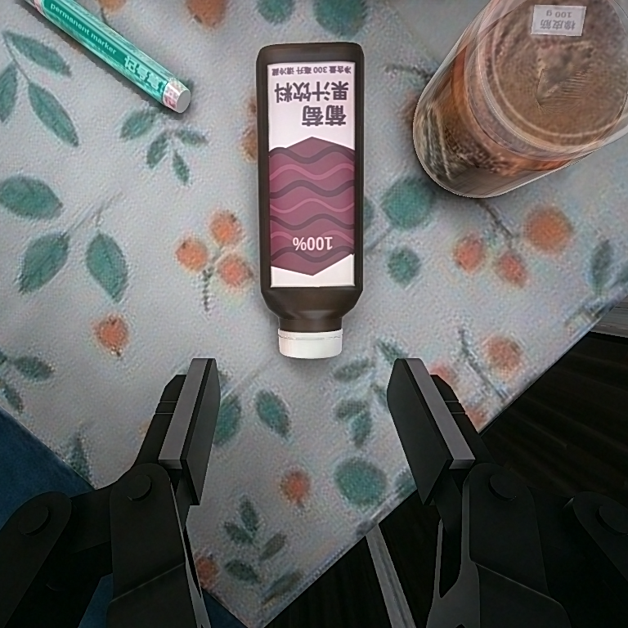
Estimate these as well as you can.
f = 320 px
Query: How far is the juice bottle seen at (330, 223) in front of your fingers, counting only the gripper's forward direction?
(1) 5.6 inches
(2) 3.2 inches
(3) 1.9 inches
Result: 2
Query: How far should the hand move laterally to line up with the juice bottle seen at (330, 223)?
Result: right 0.7 inches
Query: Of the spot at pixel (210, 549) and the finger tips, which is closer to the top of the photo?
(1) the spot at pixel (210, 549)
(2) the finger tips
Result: 2
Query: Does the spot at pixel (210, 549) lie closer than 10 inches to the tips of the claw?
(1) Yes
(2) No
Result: 1
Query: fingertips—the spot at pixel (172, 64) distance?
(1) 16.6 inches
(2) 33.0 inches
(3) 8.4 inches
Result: 3
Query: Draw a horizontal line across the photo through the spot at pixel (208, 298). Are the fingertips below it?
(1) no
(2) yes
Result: 2
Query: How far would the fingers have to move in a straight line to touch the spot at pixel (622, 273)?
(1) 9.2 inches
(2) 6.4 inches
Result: 1
